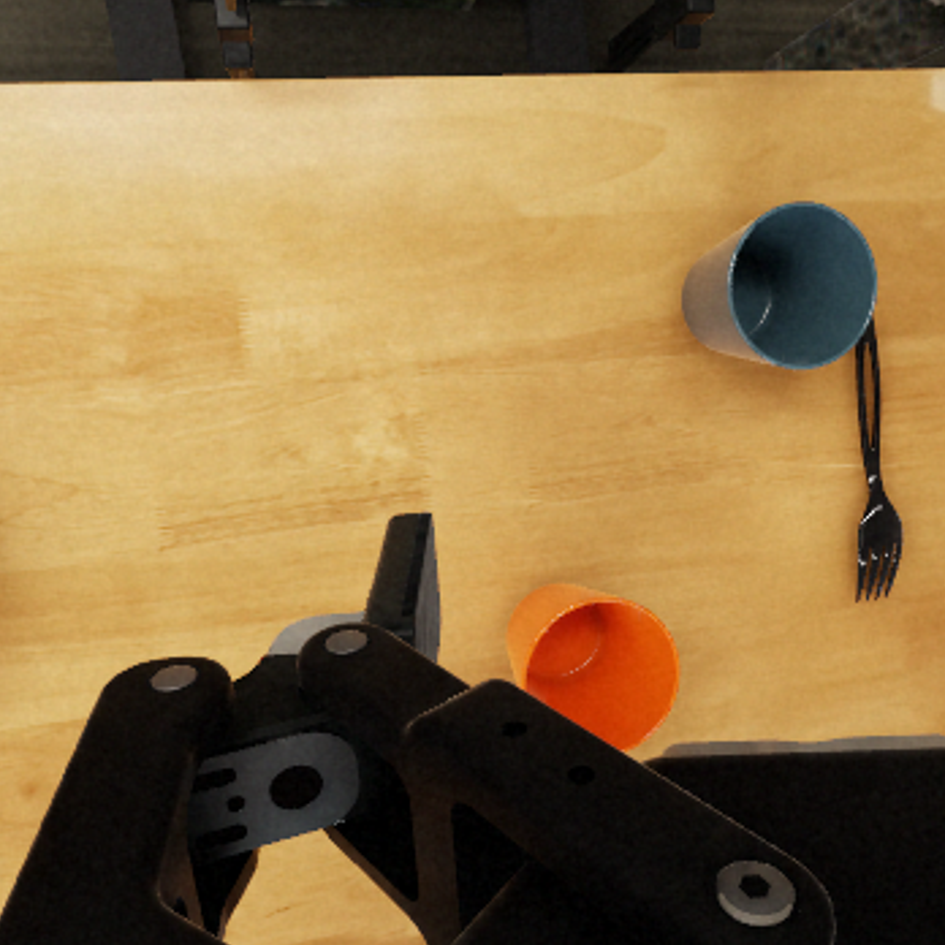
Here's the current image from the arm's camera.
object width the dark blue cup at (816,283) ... 0.090 m
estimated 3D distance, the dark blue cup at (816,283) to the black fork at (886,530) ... 0.150 m
